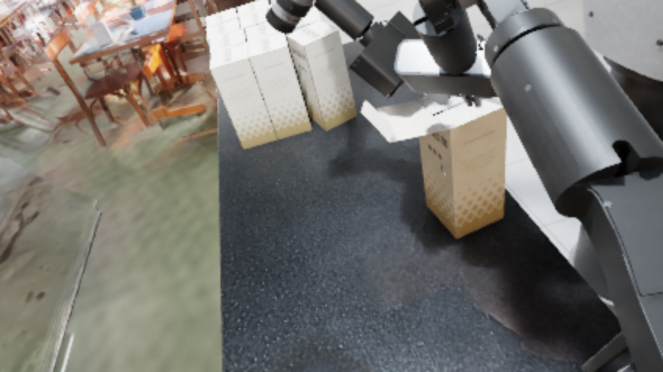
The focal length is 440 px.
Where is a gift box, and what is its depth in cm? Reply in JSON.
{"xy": [466, 177], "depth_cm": 72.0}
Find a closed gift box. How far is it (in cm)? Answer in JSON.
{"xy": [333, 108], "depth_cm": 114.8}
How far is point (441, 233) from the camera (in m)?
0.819
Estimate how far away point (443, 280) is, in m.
0.743
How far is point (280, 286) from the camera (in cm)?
81.8
